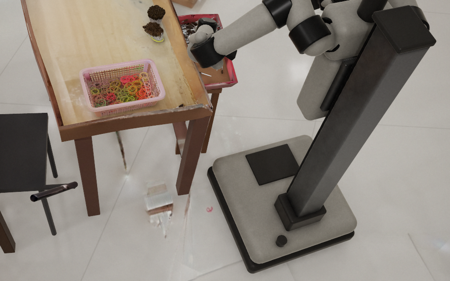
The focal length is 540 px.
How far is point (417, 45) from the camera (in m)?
1.268
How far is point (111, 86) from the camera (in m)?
1.695
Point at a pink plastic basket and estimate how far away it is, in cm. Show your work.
Location: (147, 101)
Endpoints: (84, 94), (160, 78)
Size in pixels = sqrt((160 - 84)**2 + (94 - 78)**2) = 78 px
Actual size ~ 23.8 cm
Depth = focal length * actual size / size in pixels = 540 * 23.8 / 78 = 164.8 cm
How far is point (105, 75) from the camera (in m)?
1.700
